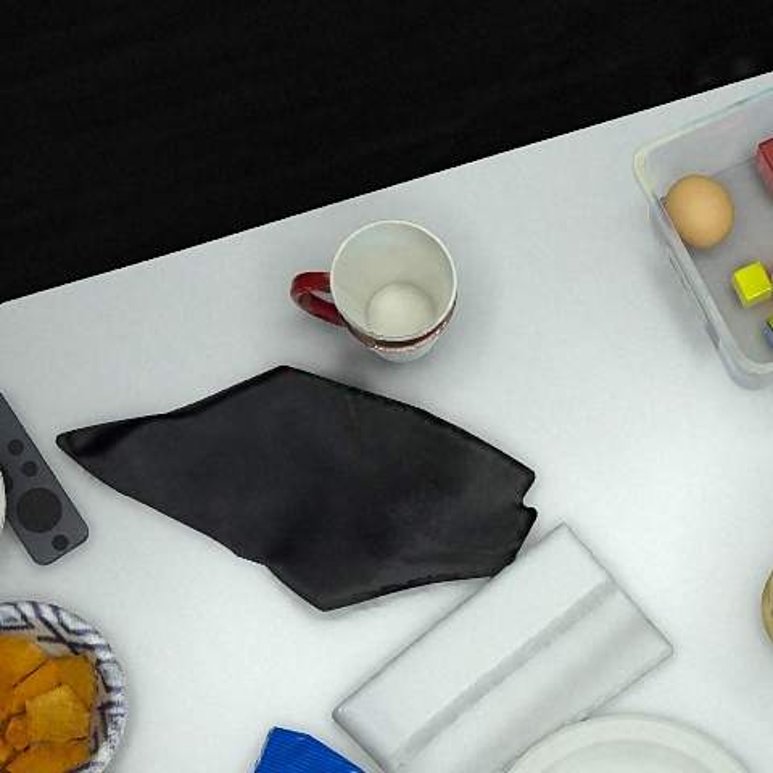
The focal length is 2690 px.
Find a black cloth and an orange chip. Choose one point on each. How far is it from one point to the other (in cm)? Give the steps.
Black cloth: at (256, 482), depth: about 200.5 cm
Orange chip: at (44, 714), depth: about 194.3 cm
Difference in the image plane: about 22.0 cm
Depth difference = 200.5 - 194.3 = 6.2 cm
Straight-line distance = sqrt(difference in the image plane^2 + depth difference^2) = sqrt(22.0^2 + 6.2^2) = 22.9 cm
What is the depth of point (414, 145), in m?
2.916
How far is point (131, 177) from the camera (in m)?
2.888
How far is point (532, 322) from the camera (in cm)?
206.8
